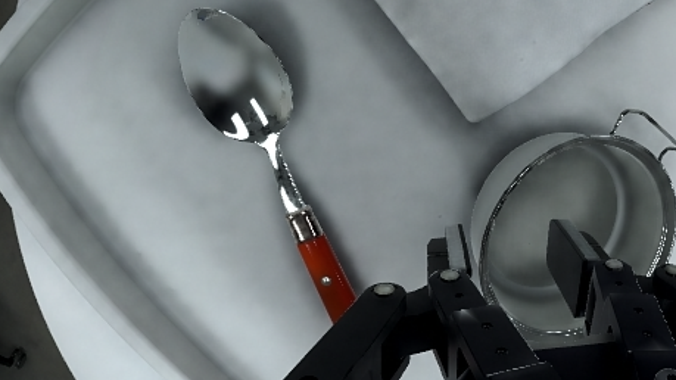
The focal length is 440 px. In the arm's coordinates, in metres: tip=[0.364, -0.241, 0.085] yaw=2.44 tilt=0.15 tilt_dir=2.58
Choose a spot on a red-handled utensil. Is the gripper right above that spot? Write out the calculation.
Red-handled utensil: at (249, 111)
Where the gripper would land: (477, 211)
Offset right in the picture ≈ -0.097 m
Offset up in the picture ≈ 0.056 m
Picture right, in the arm's axes = (cos(yaw), sin(yaw)) = (cos(2.44), sin(2.44)) = (-0.764, 0.645)
Picture up, in the arm's axes = (-sin(yaw), cos(yaw)) = (-0.645, -0.764)
Move = offset right × picture right + offset up × picture up = -0.097 × (-0.764, 0.645) + 0.056 × (-0.645, -0.764) = (0.038, -0.105) m
Goal = tip + move = (0.364, -0.241) + (0.038, -0.105) = (0.402, -0.346) m
Distance to move = √(0.038² + (-0.105)²) = 0.112 m
Lined up (within 0.02 m)? 0.112 ≥ 0.02, so no
